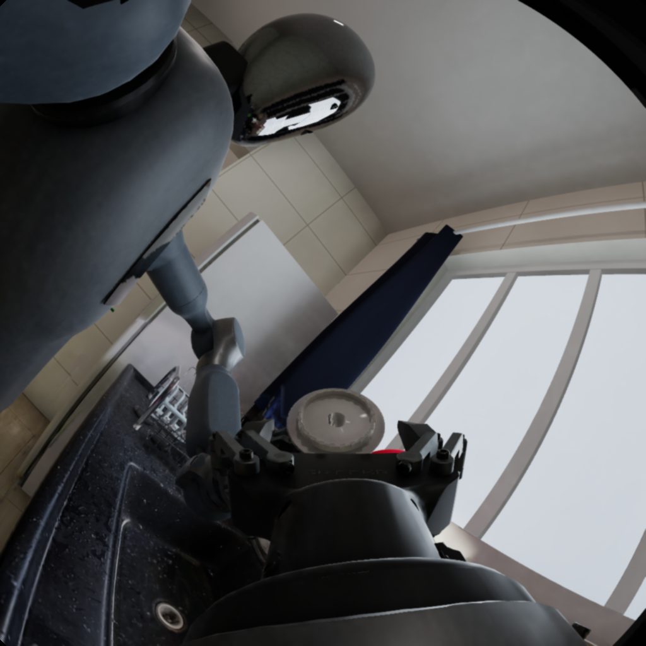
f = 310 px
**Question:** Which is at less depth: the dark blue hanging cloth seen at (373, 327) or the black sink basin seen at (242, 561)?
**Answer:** black sink basin

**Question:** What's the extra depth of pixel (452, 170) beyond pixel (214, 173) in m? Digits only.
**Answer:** 1.194

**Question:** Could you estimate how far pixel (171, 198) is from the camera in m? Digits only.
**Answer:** 0.205

